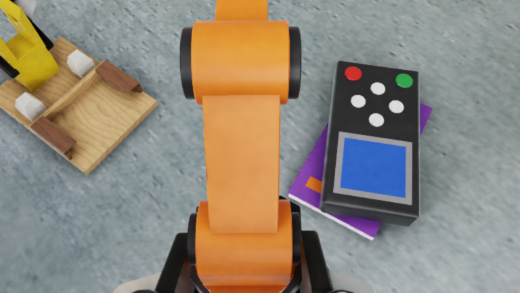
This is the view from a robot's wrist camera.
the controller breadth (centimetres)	6.0
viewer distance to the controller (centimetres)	30.1
